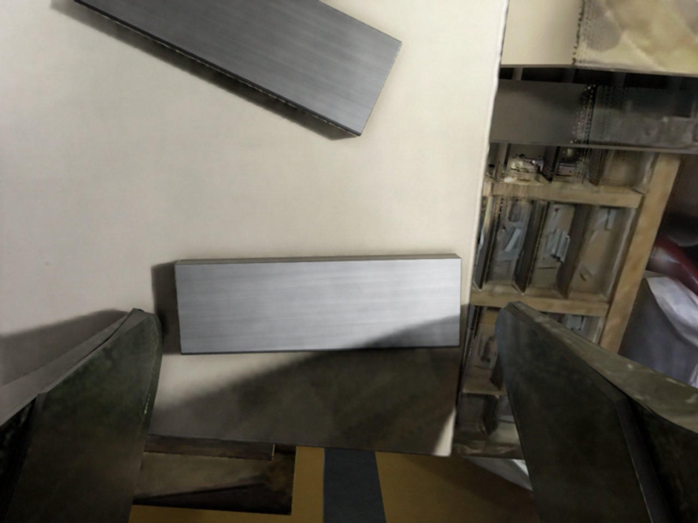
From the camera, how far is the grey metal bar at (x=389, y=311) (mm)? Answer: 144mm
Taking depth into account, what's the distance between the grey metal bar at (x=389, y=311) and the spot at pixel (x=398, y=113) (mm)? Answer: 49mm
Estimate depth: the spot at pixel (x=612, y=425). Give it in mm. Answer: 88mm
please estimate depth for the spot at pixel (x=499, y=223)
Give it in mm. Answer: 503mm
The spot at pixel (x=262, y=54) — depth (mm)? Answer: 131mm
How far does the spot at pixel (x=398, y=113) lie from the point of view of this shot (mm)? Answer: 141mm
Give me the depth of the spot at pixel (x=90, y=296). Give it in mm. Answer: 146mm
